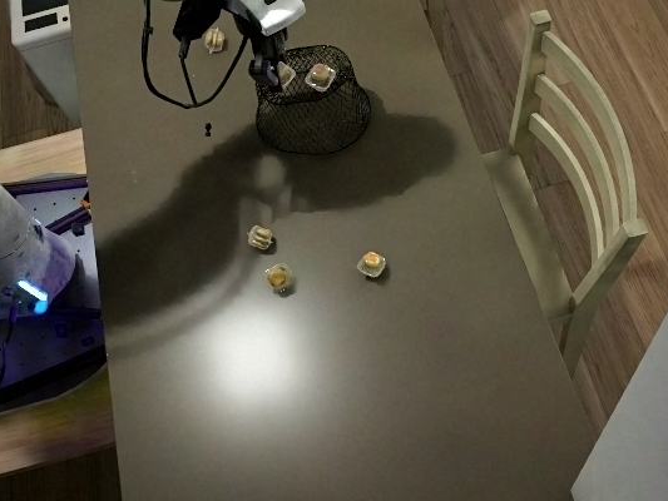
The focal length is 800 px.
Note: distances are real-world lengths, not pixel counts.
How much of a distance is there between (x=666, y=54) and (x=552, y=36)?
127.3 centimetres

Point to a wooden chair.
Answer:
(563, 302)

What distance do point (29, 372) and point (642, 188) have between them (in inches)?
65.22

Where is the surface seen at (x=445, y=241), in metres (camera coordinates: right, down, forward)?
(0.171, -0.014, 1.224)

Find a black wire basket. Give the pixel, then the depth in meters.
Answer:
(305,99), 1.252 meters

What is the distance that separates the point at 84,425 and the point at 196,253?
36.8 cm

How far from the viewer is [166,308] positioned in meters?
1.245

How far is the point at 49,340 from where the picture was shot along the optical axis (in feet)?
4.746

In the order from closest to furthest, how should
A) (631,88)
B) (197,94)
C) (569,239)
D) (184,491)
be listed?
(184,491), (197,94), (569,239), (631,88)

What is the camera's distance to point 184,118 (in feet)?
4.628

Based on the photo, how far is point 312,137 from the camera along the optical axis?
4.432ft

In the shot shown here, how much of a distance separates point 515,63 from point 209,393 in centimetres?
170.9

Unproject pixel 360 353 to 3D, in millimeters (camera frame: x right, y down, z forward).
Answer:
(38, 150, 1163)

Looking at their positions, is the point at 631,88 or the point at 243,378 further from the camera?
the point at 631,88

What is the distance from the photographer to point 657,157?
2261mm

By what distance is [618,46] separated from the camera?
2.455m

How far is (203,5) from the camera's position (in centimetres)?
108.5

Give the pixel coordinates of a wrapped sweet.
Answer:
(278, 273)

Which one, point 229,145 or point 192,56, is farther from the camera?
point 192,56

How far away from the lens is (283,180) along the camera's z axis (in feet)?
4.329
